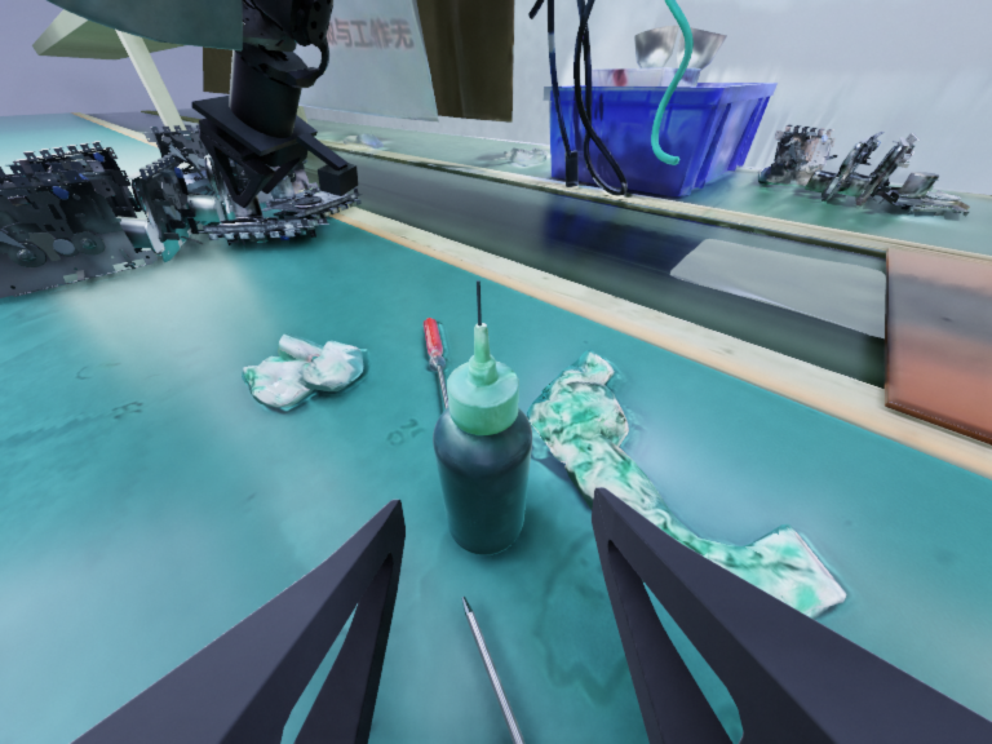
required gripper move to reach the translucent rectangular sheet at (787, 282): 304 mm right, 27 mm up, 269 mm forward
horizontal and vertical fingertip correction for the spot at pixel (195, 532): 134 mm left, 44 mm down
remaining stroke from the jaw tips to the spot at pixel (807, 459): 60 mm
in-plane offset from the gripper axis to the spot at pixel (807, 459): 164 mm right, 30 mm down
